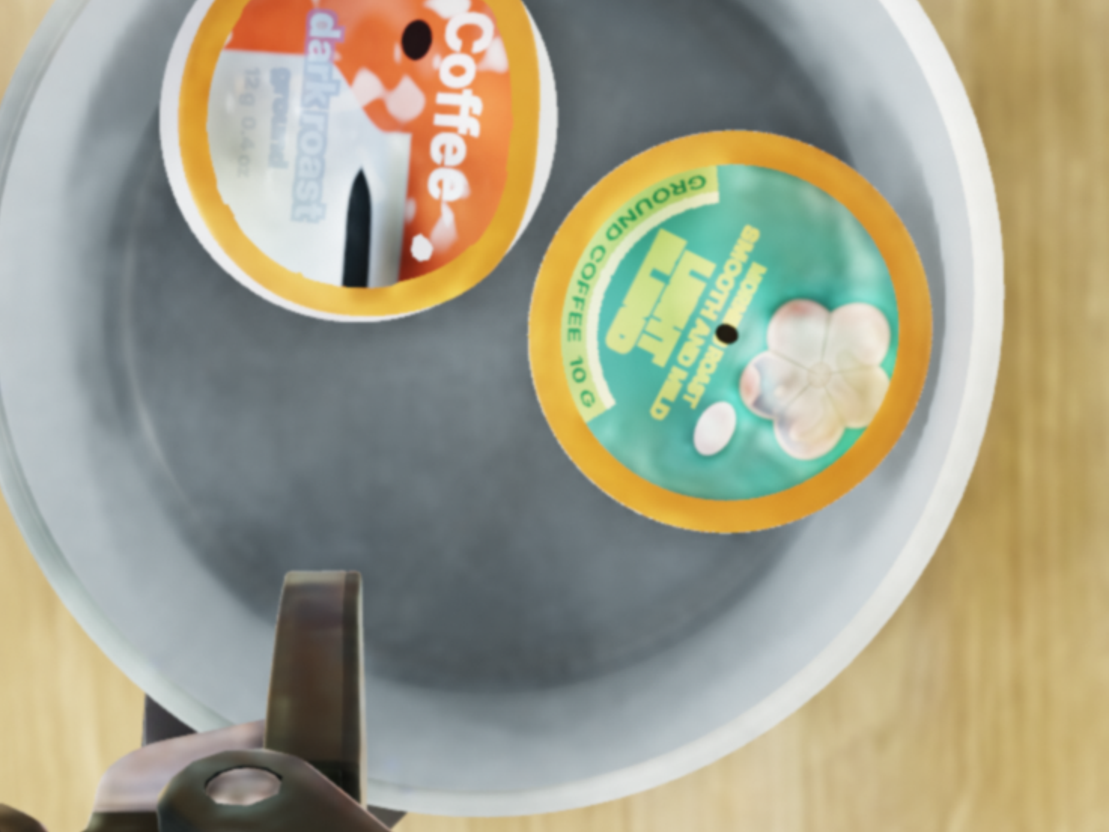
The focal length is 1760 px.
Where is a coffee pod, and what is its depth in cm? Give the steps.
Location: (434, 88)
Edge pixels: (159, 118), (556, 118)
Span in the image = 556 - 159 = 397 px
Physical span: about 5.1 cm
Depth = focal length * physical span / span in the image = 1760 * 5.1 / 397 = 22.6 cm
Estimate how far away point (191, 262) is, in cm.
27.2
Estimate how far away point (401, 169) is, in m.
0.225
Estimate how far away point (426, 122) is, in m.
0.224
